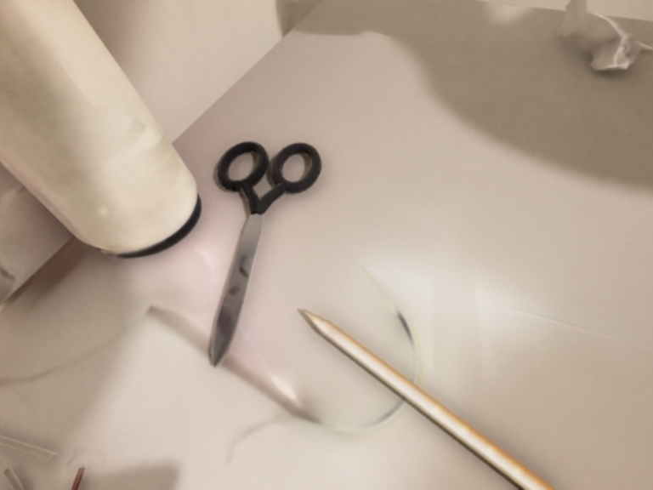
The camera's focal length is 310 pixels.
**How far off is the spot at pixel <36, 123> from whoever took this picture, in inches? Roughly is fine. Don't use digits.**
four inches

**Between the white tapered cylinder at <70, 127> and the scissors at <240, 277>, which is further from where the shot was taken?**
the scissors

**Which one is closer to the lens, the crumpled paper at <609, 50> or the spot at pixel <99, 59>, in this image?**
the spot at pixel <99, 59>

